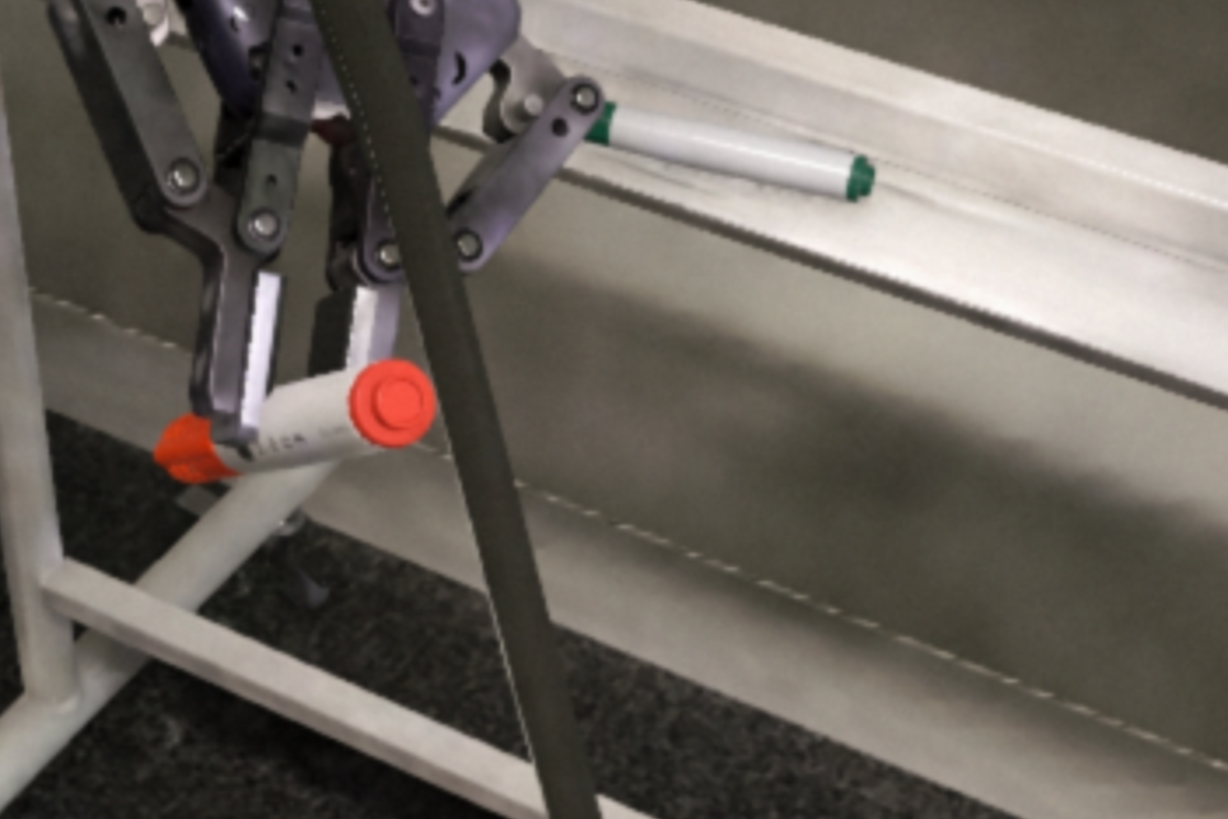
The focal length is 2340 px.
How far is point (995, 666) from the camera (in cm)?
138.4
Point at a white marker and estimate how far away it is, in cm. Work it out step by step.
Position in the image: (379, 393)
Opposite edges: (315, 378), (331, 461)
Apparent size = √((331 - 315)² + (461 - 378)²) = 85 px
Real size ≈ 1.7 cm
Distance from the camera = focal length × real size / apparent size = 2340 × 1.7 / 85 = 46.8 cm
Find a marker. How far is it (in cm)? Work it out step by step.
Position in the image: (851, 169)
Opposite edges: (609, 124), (874, 183)
Apparent size = √((874 - 609)² + (183 - 124)²) = 271 px
Real size ≈ 9.6 cm
Distance from the camera = focal length × real size / apparent size = 2340 × 9.6 / 271 = 82.9 cm
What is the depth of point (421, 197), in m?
0.225
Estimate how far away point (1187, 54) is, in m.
1.104
